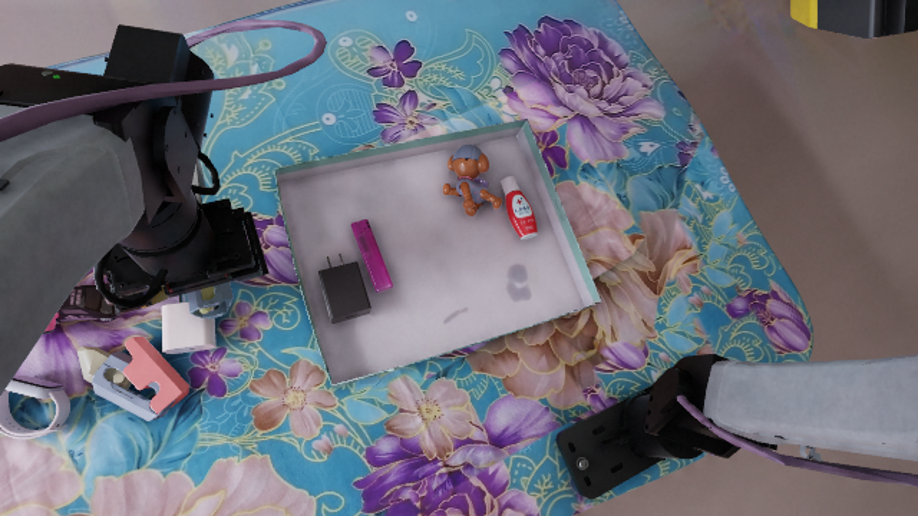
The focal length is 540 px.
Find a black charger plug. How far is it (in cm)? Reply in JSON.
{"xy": [343, 295], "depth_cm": 53.8}
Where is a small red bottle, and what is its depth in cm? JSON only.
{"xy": [521, 225], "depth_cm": 61.7}
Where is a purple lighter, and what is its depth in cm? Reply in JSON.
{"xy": [366, 244], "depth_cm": 57.8}
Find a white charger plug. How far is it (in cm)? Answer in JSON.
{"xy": [174, 336], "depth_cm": 49.8}
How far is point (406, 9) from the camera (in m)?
0.691
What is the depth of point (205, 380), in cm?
51.6
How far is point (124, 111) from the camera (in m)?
0.238
